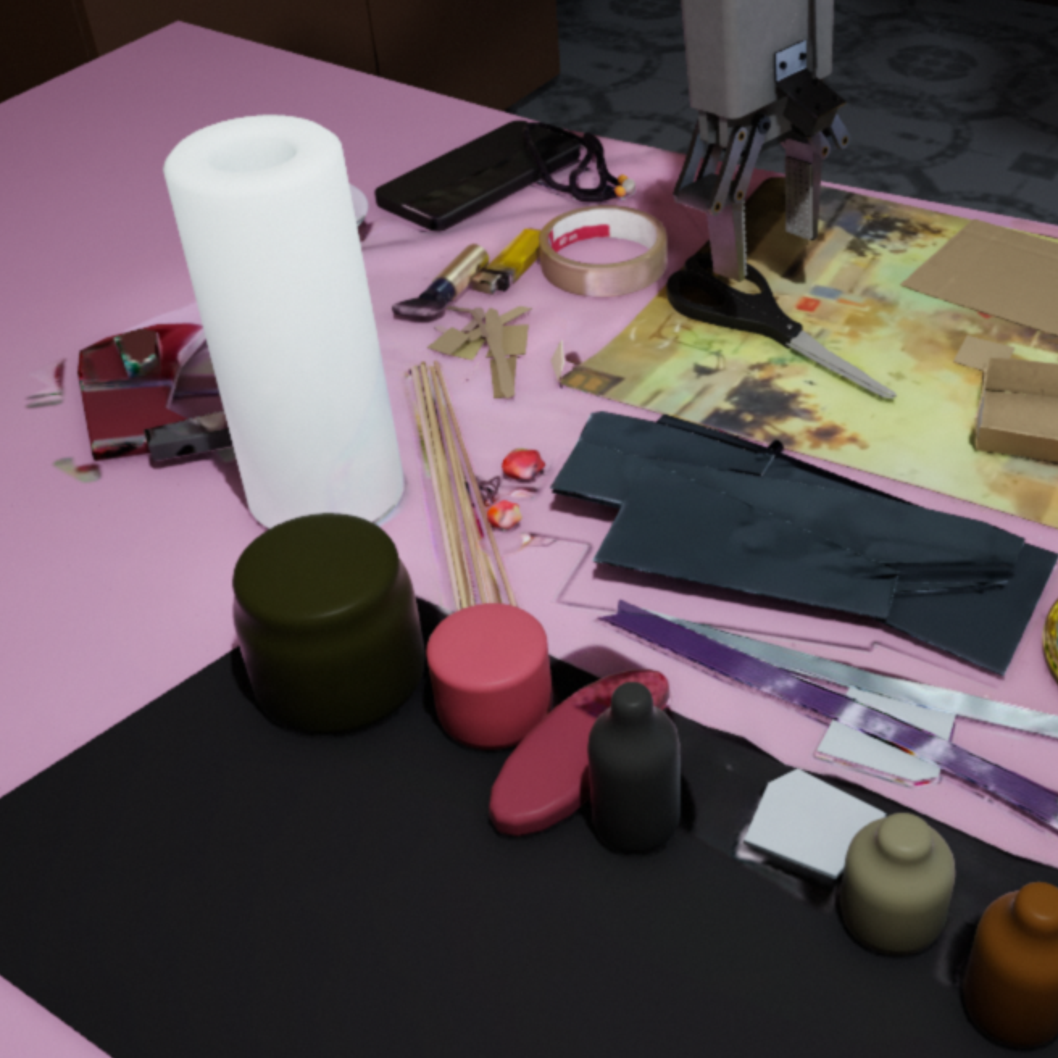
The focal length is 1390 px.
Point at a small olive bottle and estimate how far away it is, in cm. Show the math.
Position in the image: (907, 866)
Edge pixels: (843, 877), (952, 890)
Size in the image = √((952 - 843)² + (890 - 877)²) = 110 px
True size ≈ 4.5 cm
Distance from the camera = focal length · true size / size in the image = 1390 · 4.5 / 110 = 56.9 cm
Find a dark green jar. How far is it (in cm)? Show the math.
Position in the image: (336, 578)
Edge pixels: (301, 516), (354, 730)
Size in the image = √((354 - 301)² + (730 - 516)²) = 220 px
True size ≈ 10.9 cm
Distance from the camera = focal length · true size / size in the image = 1390 · 10.9 / 220 = 68.9 cm
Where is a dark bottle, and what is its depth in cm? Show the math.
Position in the image: (616, 757)
Edge pixels: (588, 768), (680, 768)
Size in the image = 680 - 588 = 92 px
True size ≈ 4.0 cm
Distance from the camera = focal length · true size / size in the image = 1390 · 4.0 / 92 = 60.4 cm
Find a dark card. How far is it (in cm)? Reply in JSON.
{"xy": [589, 465], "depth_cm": 81.2}
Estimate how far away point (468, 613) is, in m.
0.68
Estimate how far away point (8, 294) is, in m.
1.01
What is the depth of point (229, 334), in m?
0.72
